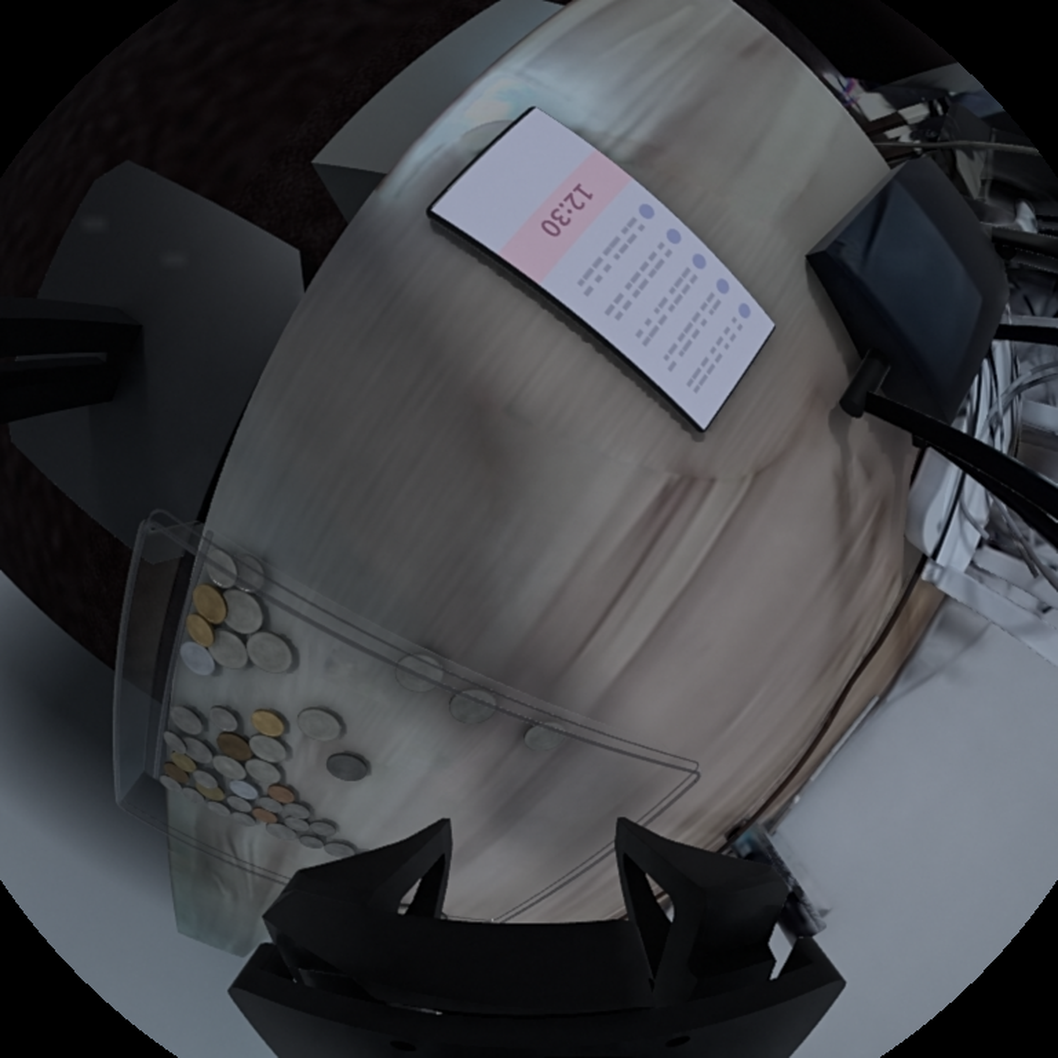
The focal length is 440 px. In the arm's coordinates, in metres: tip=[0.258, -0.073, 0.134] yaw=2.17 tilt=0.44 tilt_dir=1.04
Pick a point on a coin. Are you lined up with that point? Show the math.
Coin: at (270, 652)
Spot straight below the gripper: (497, 682)
Gap right in the image ~ -0.112 m
Gap up in the image ~ 0.027 m
Image right, in the arm's axes = (cos(yaw), sin(yaw)) = (cos(2.17), sin(2.17)) = (-0.564, 0.826)
Image up, in the arm's axes = (-sin(yaw), cos(yaw)) = (-0.826, -0.564)
Move = gap right * image right + gap up * image up = -0.112 * (-0.564, 0.826) + 0.027 * (-0.826, -0.564) = (0.041, -0.108) m
New position = tip + move = (0.258, -0.073) + (0.041, -0.108) = (0.299, -0.181) m
Distance to move = sqrt(0.041**2 + (-0.108)**2) = 0.116 m
Lined up (within 0.02 m)? 0.116 >= 0.02, so no
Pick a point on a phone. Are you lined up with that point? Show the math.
Phone: at (612, 247)
Spot straight below the gripper: (497, 682)
Gap right in the image ~ 0.050 m
Gap up in the image ~ 0.202 m
Image right, in the arm's axes = (cos(yaw), sin(yaw)) = (cos(2.17), sin(2.17)) = (-0.564, 0.826)
Image up, in the arm's axes = (-sin(yaw), cos(yaw)) = (-0.826, -0.564)
Move = gap right * image right + gap up * image up = 0.050 * (-0.564, 0.826) + 0.202 * (-0.826, -0.564) = (-0.195, -0.073) m
New position = tip + move = (0.258, -0.073) + (-0.195, -0.073) = (0.063, -0.146) m
Distance to move = sqrt((-0.195)**2 + (-0.073)**2) = 0.208 m
Lined up (within 0.02 m)? 0.208 >= 0.02, so no
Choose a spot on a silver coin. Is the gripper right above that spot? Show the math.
Silver coin: at (240, 609)
Spot straight below the gripper: (497, 682)
Gap right in the image ~ -0.122 m
Gap up in the image ~ 0.052 m
Image right, in the arm's axes = (cos(yaw), sin(yaw)) = (cos(2.17), sin(2.17)) = (-0.564, 0.826)
Image up, in the arm's axes = (-sin(yaw), cos(yaw)) = (-0.826, -0.564)
Move = gap right * image right + gap up * image up = -0.122 * (-0.564, 0.826) + 0.052 * (-0.826, -0.564) = (0.026, -0.130) m
New position = tip + move = (0.258, -0.073) + (0.026, -0.130) = (0.284, -0.203) m
Distance to move = sqrt(0.026**2 + (-0.130)**2) = 0.133 m
Lined up (within 0.02 m)? 0.133 >= 0.02, so no
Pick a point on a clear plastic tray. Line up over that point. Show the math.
Clear plastic tray: at (506, 823)
Spot straight below the gripper: (497, 682)
Gap right in the image ~ 0.001 m
Gap up in the image ~ -0.137 m
Image right, in the arm's axes = (cos(yaw), sin(yaw)) = (cos(2.17), sin(2.17)) = (-0.564, 0.826)
Image up, in the arm's axes = (-sin(yaw), cos(yaw)) = (-0.826, -0.564)
Move = gap right * image right + gap up * image up = 0.001 * (-0.564, 0.826) + (-0.137) * (-0.826, -0.564) = (0.113, 0.078) m
New position = tip + move = (0.258, -0.073) + (0.113, 0.078) = (0.371, 0.005) m
Distance to move = sqrt(0.113**2 + 0.078**2) = 0.137 m
Lined up already (within 0.02 m)? 0.137 >= 0.02, so no
